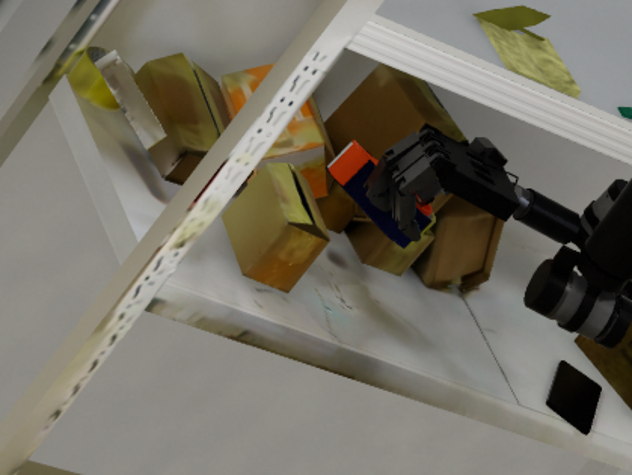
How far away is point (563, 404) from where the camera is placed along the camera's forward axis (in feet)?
14.280

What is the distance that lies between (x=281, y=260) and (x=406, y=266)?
363mm

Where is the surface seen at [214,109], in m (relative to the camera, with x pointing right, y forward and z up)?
(-0.148, 4.212, 0.188)

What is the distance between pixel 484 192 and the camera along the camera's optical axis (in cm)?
400.8

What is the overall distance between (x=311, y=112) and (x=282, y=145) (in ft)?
0.274

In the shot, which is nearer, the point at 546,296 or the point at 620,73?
the point at 546,296

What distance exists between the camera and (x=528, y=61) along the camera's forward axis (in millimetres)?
3920

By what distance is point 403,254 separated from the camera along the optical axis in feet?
14.231

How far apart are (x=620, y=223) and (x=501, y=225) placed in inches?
22.92

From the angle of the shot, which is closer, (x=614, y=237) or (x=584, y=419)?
(x=614, y=237)

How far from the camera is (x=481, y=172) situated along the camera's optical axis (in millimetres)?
4036

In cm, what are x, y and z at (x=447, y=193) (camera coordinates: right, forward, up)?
(18.9, 413.9, 6.3)

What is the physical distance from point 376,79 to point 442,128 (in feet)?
0.485

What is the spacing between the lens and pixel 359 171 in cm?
411.0

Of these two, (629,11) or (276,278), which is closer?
(276,278)

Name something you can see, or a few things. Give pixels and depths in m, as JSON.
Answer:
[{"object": "black phone", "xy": [570, 397], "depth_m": 4.391}, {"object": "small brown box", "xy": [282, 214], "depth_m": 4.021}, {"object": "yellow-green flat square", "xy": [528, 49], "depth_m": 3.962}]

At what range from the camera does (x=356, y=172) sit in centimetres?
411.1

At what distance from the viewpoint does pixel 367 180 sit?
407.3 cm
